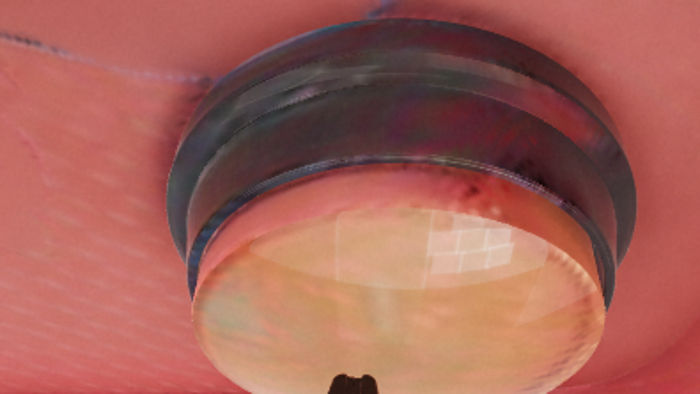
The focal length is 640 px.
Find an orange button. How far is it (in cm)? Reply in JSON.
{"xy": [511, 208], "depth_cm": 8.9}
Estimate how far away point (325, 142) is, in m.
0.09
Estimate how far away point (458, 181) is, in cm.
8.8
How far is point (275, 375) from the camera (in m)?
0.11
